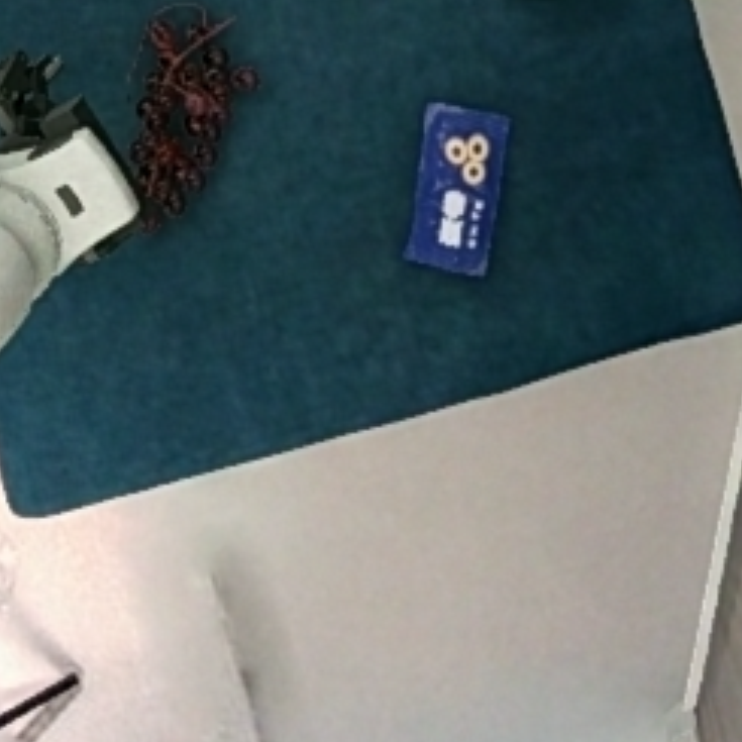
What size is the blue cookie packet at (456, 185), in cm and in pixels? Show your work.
Physical size ≈ 12.3 cm
Edge pixels: (444, 268), (469, 109)
Apparent size = sqrt((469 - 444)^2 + (268 - 109)^2) = 161 px
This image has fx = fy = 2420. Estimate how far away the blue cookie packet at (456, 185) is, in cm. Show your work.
Distance = focal length * physical size / apparent size = 2420 * 12.3 / 161 = 184.9 cm
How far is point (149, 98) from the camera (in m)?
1.850
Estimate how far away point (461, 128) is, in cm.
183.8
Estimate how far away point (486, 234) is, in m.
1.841
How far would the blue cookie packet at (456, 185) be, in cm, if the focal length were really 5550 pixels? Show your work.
Distance = focal length * physical size / apparent size = 5550 * 12.3 / 161 = 424.0 cm
